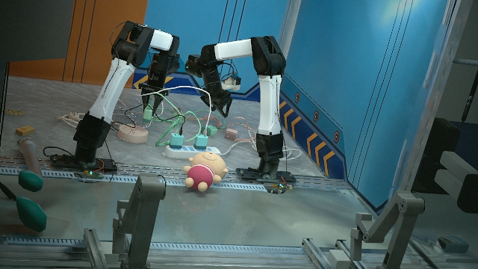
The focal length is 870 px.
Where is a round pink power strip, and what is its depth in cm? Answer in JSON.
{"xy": [133, 136], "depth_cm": 289.2}
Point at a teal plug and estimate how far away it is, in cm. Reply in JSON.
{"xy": [203, 141], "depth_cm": 289.8}
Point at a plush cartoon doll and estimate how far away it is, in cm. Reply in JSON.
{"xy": [213, 167], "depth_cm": 270.8}
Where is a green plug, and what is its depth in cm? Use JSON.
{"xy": [147, 119], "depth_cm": 290.7}
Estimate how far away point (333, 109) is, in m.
3.149
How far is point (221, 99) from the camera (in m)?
3.004
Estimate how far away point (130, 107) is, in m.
3.218
